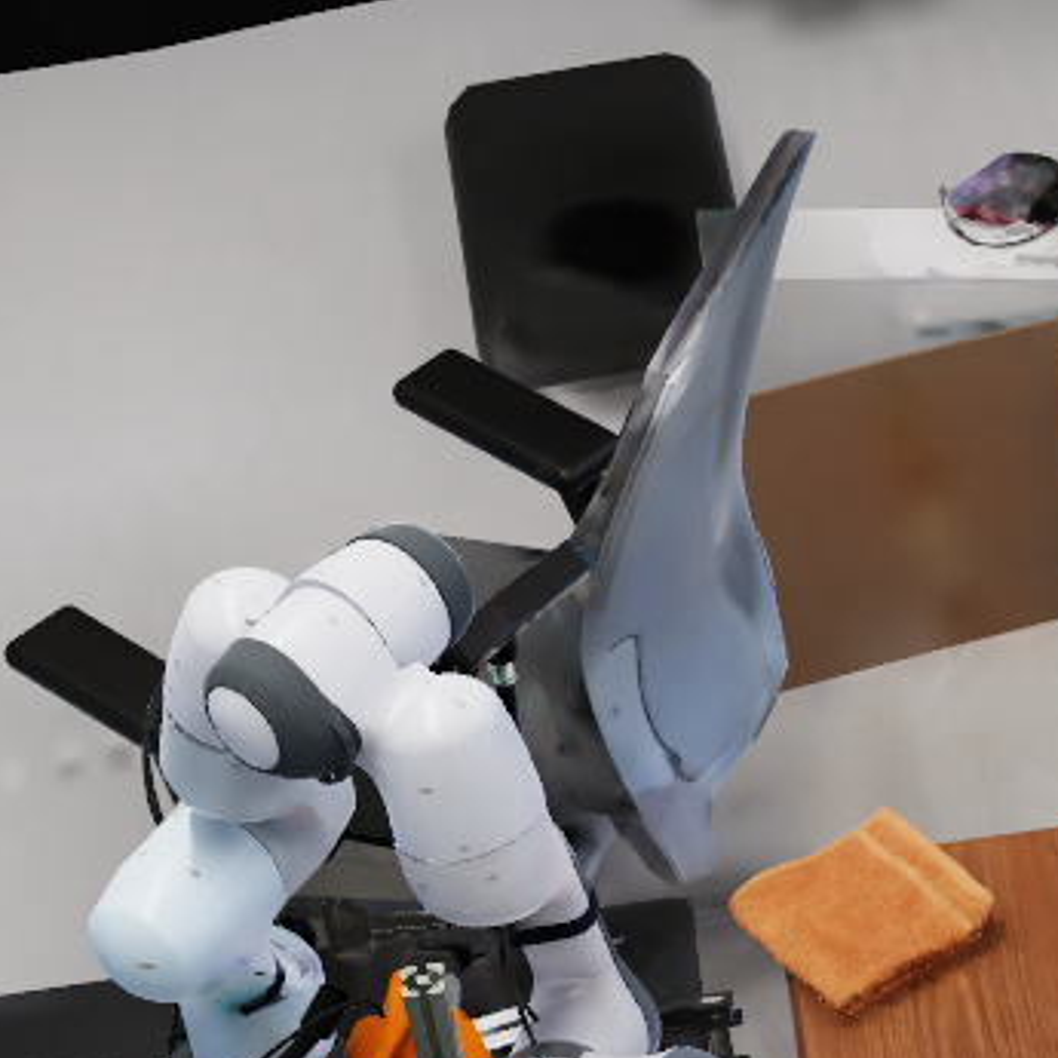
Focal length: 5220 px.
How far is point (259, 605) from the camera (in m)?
3.717
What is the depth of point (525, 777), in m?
3.667
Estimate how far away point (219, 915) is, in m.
3.865
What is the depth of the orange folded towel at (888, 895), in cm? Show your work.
Real size ≈ 17.0 cm
Endpoints: (779, 962), (951, 858)
Size in the image = √((951 − 779)² + (962 − 858)²) = 201 px
Distance = focal length × real size / size in the image = 5220 × 17.0 / 201 = 441.5 cm
